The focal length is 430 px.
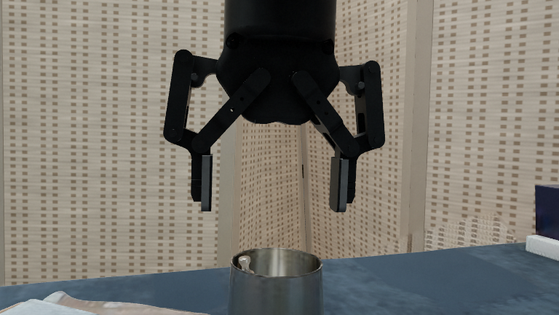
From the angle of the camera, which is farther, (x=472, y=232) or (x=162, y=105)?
(x=162, y=105)

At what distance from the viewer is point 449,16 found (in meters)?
0.864

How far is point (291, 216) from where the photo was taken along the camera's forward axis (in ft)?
4.313

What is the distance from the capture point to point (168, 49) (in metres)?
0.920

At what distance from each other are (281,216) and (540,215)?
2.385 ft

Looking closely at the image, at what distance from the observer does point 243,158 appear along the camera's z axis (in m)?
1.000

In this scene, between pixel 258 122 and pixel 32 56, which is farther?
pixel 32 56

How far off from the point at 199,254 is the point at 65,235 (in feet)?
0.954

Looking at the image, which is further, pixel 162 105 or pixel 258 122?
pixel 162 105

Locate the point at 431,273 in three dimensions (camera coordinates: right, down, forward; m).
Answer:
(0.187, 0.142, 0.532)

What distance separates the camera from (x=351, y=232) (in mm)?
1180

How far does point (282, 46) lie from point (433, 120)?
0.690m

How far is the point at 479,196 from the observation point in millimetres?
843

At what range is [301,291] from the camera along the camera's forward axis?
0.278 m

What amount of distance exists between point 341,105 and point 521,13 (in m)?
0.500

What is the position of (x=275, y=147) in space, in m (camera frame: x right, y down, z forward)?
(-0.011, -0.028, 1.228)

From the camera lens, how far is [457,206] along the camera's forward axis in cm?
87.0
